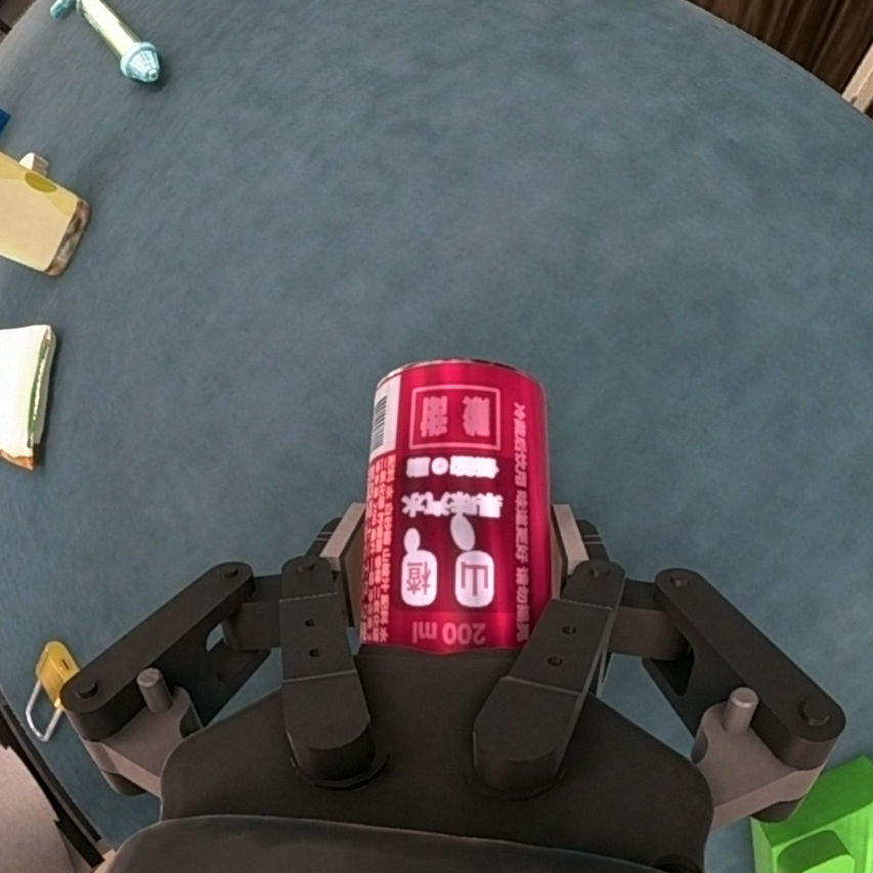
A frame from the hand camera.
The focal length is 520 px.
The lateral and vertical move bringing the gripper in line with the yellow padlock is 10.4 inches to the left and 5.5 inches down.
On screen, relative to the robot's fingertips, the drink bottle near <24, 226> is higher.
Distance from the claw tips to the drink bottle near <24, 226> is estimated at 13.2 inches.
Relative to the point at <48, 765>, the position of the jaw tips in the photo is higher.
